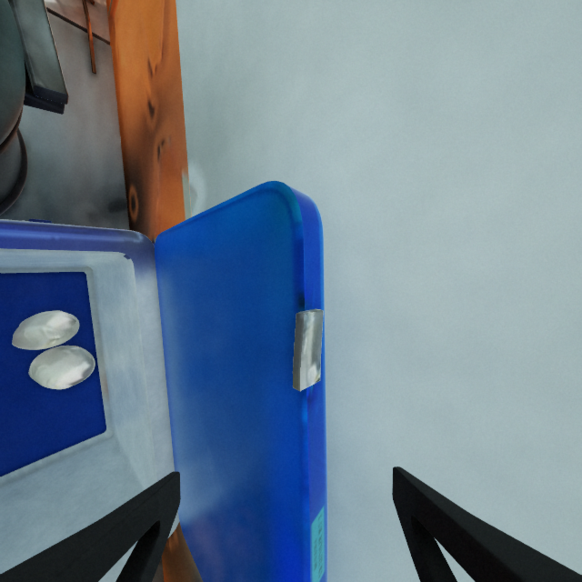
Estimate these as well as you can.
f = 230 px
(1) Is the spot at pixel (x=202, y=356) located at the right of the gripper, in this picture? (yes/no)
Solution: No.
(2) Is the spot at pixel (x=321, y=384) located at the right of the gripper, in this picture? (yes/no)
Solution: Yes.
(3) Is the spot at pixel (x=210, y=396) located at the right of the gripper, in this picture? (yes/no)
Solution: No.
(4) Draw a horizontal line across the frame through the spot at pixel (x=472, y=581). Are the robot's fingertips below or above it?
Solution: Above.
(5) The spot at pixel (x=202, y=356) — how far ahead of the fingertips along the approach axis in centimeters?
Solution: 15
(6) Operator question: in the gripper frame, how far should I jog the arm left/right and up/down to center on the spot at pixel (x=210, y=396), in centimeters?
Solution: 8 to the left, 4 down
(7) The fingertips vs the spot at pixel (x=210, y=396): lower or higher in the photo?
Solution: Lower.
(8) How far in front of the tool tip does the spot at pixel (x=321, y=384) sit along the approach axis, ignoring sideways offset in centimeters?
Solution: 6
